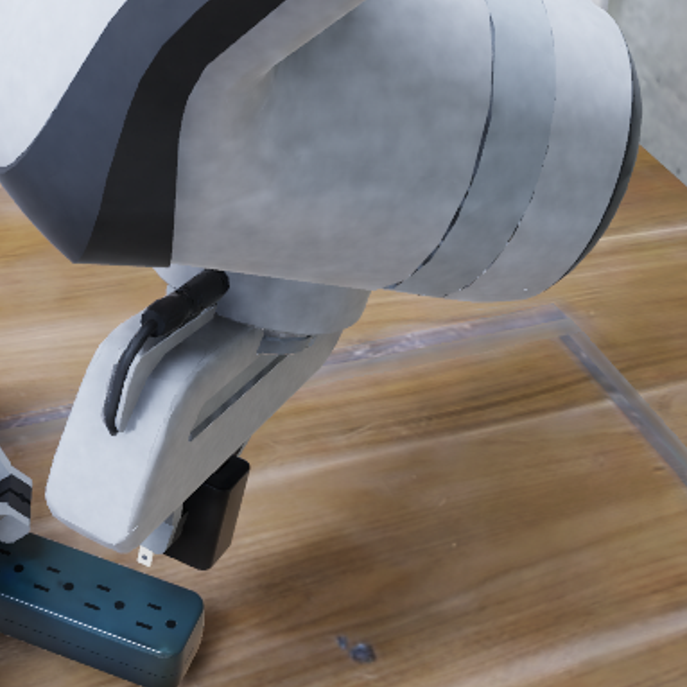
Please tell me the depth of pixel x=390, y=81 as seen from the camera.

Around 275 mm.

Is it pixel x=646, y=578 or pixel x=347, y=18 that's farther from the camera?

It's pixel x=646, y=578.

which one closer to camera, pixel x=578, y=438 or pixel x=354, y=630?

Pixel x=354, y=630 is nearer.

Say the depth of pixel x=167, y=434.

The depth is 373 mm.

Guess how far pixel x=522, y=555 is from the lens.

Pixel x=522, y=555 sits about 687 mm away.

